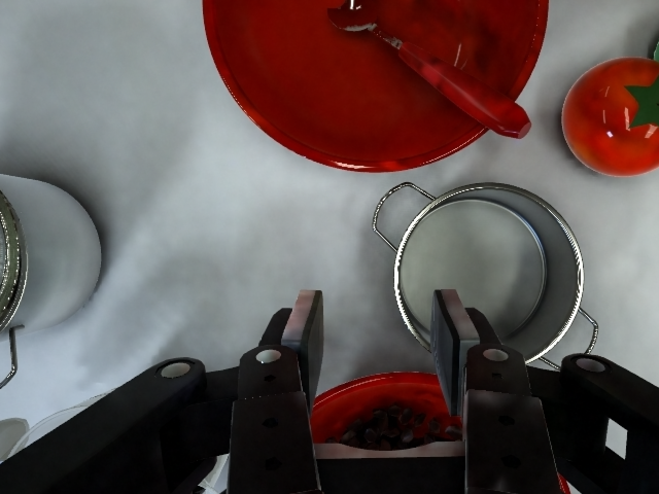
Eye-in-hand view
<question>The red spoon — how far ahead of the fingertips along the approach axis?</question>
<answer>about 0.11 metres</answer>
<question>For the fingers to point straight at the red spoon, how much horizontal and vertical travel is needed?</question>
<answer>0.02 metres right, 0.09 metres up</answer>
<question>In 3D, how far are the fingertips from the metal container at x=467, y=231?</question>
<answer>about 0.14 metres</answer>
